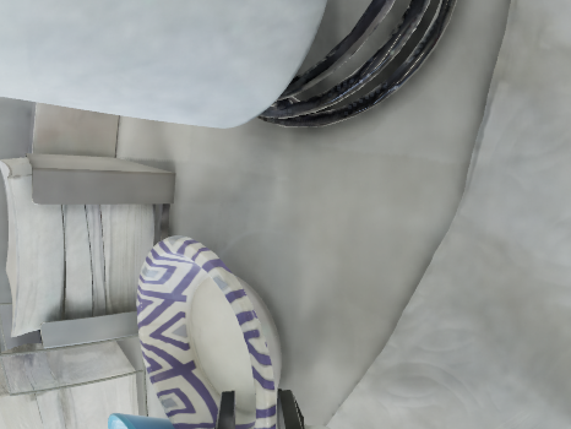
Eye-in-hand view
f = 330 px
* **the napkin holder seen at column 65, row 177–the patterned paper bowl seen at column 192, row 340 distance (cm):** 15
* **farther one between the black wire stand seen at column 299, row 112 and the spot at column 11, row 416:** spot at column 11, row 416
* **range to the napkin holder seen at column 65, row 177 (cm):** 19
* **viewer distance to the patterned paper bowl seen at column 192, row 340 (cm):** 24
* **depth to the spot at column 392, row 410 (cm):** 13
* **the spot at column 468, row 140 camera range (cm):** 11
* **the spot at column 331, row 226 depth from viewpoint (cm):** 15
